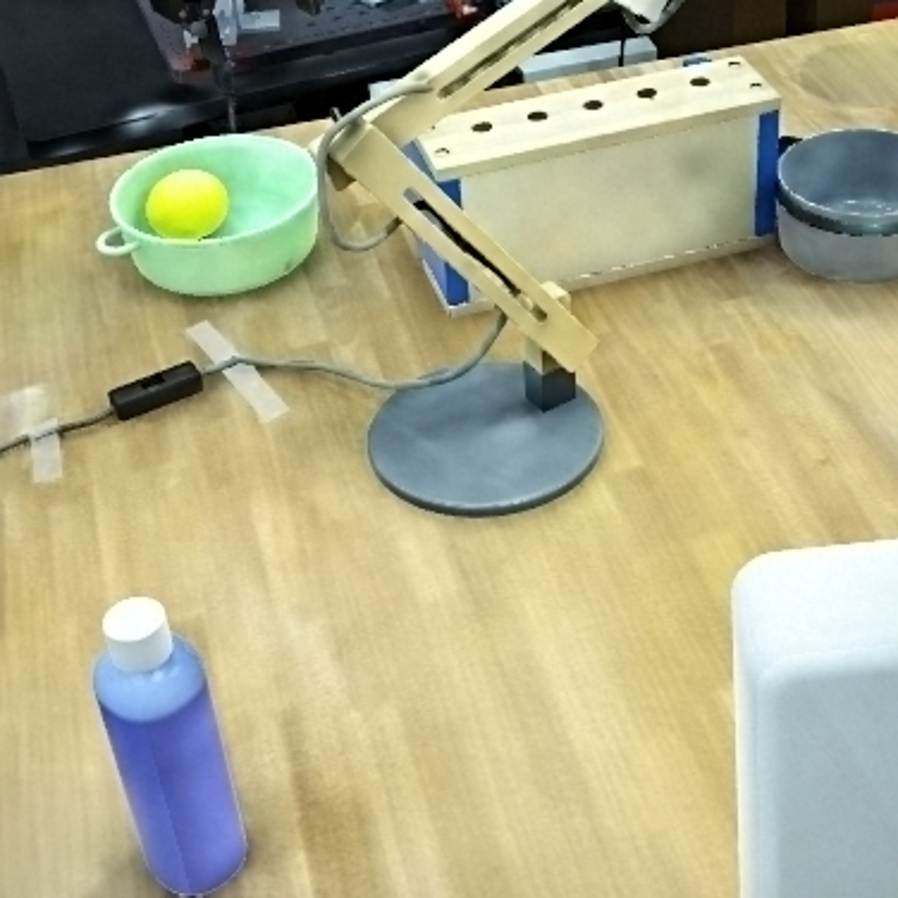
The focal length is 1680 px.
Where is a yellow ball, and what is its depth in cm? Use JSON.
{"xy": [170, 199], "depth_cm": 124.1}
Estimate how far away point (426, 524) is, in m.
1.005
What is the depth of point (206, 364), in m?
1.151
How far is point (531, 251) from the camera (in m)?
1.166
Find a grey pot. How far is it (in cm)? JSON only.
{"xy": [889, 177], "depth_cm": 124.7}
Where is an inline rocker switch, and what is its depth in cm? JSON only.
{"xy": [158, 392], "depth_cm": 110.5}
